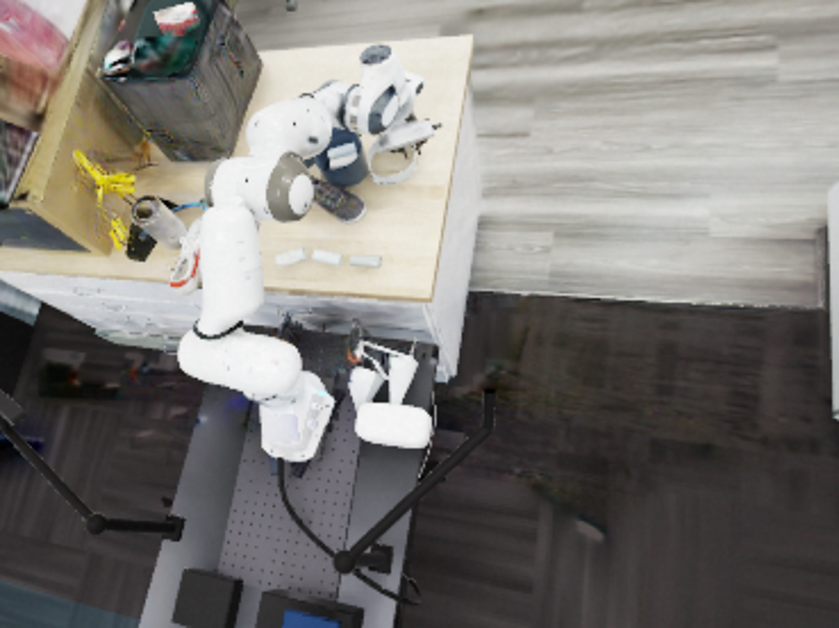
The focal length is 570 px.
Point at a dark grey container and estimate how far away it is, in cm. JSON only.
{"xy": [198, 80], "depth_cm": 150.3}
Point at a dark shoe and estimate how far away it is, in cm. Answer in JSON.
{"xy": [346, 203], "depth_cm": 153.5}
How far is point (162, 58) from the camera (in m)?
1.535
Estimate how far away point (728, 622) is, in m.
1.749
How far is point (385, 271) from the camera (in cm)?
148.7
